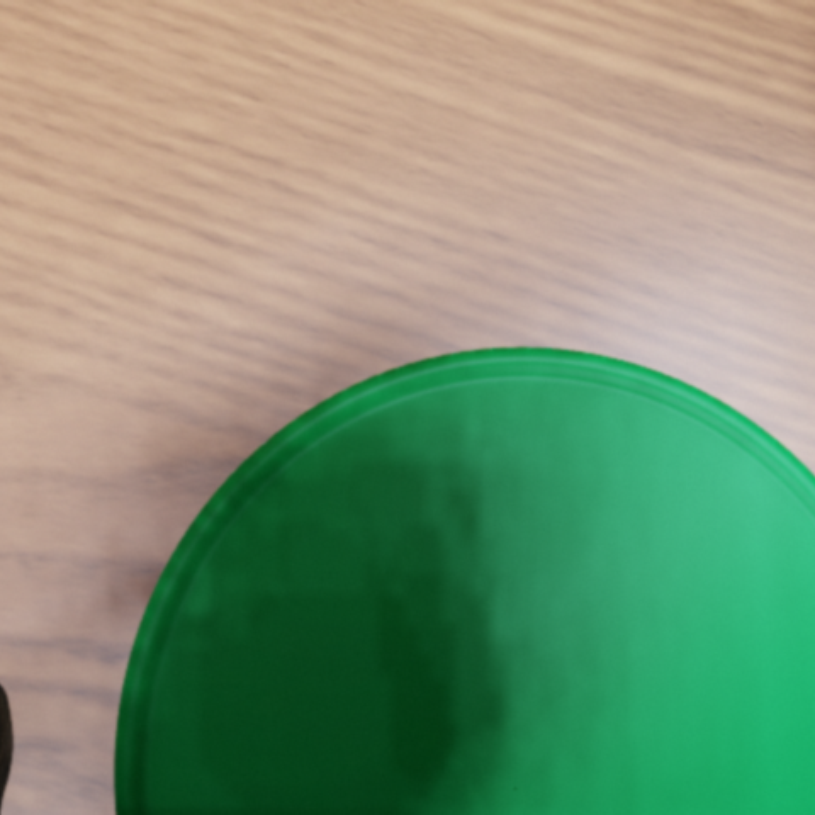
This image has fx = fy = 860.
Q1. what move, relative to the hand itself, reaches the spot at pixel (97, 695)
In inches, please. Count right and down and forward as positive.
A1. [-2.1, 1.5, 1.5]

Q2. Distance, please: fingertips to the spot at pixel (279, 158). In inches, please.
A2. 4.0

